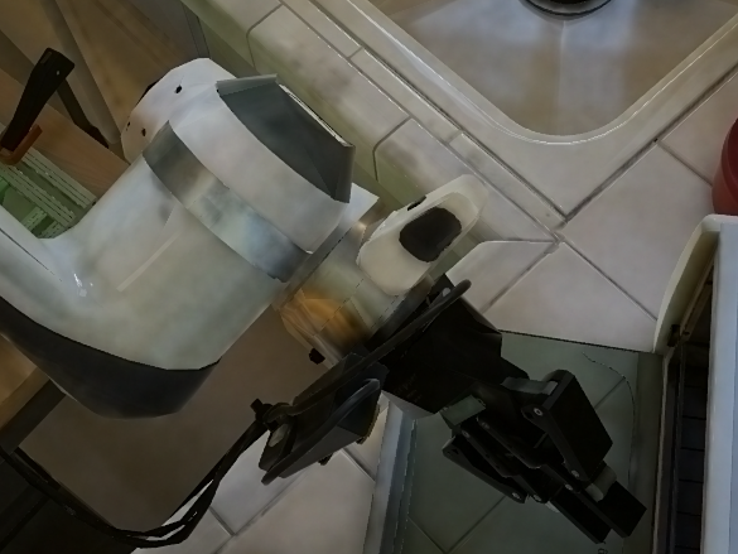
Prompt: which one is more distant point 622,120 or point 145,134
Response: Point 622,120

Prompt: Estimate the true distance between point 651,316 and point 300,178. Say it as you would aloud.
Response: Thirty-eight centimetres

Prompt: How far would I have to move to get from point 699,383 to point 438,67 in a straight line? Say it as you would aloud.
Response: Thirty-three centimetres

Prompt: depth check: point 438,67 vs point 300,178, which is farther
Response: Point 438,67

Prompt: Where along the depth axis is point 376,83, counting from the camera? Say it as you would aloud.
Response: Ninety-one centimetres

